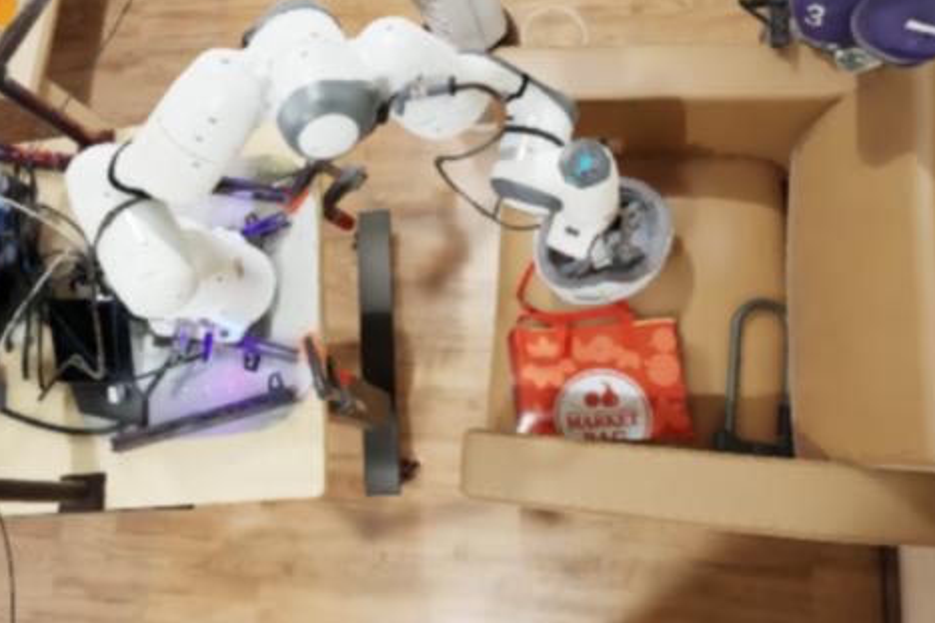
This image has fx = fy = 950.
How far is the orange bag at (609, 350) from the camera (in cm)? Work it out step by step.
Real size ≈ 29.0 cm
Edge pixels: (508, 350), (678, 350)
Size in pixels = 678 - 508 = 170 px
Distance = focal length · real size / size in pixels = 950 · 29.0 / 170 = 162.1 cm
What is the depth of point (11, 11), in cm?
222.3
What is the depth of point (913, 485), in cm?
131.0
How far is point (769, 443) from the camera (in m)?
1.606
